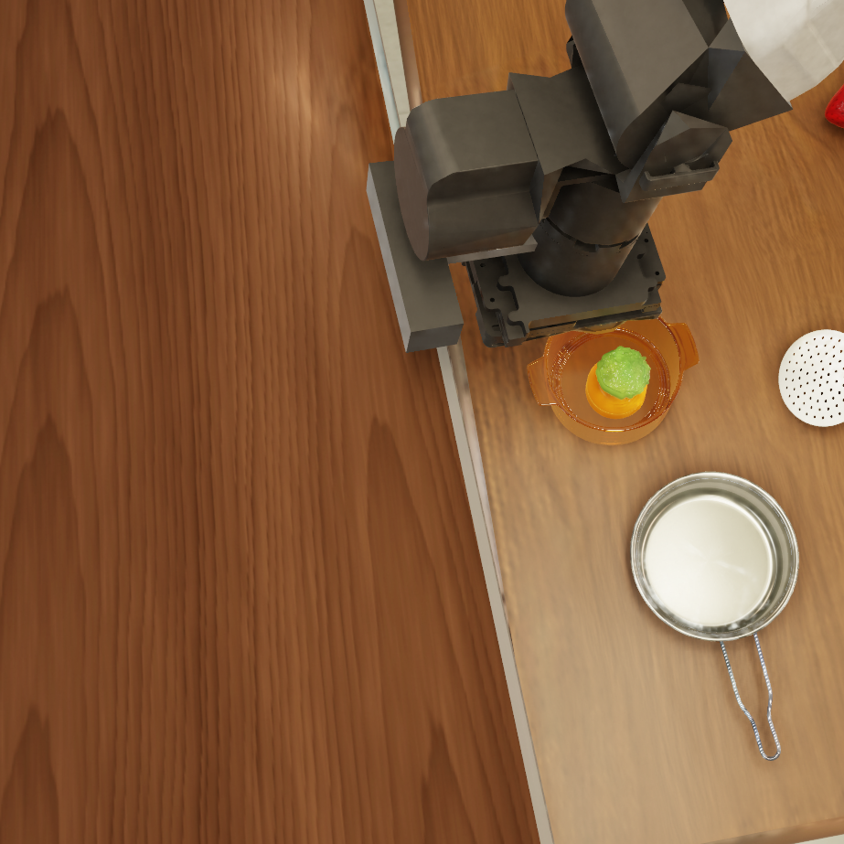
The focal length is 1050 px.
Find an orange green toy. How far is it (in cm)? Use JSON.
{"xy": [623, 371], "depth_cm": 61.2}
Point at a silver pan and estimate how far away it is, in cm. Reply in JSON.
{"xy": [722, 569], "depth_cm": 62.2}
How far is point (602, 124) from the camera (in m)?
0.430
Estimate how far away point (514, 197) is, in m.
0.435
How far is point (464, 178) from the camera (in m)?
0.413
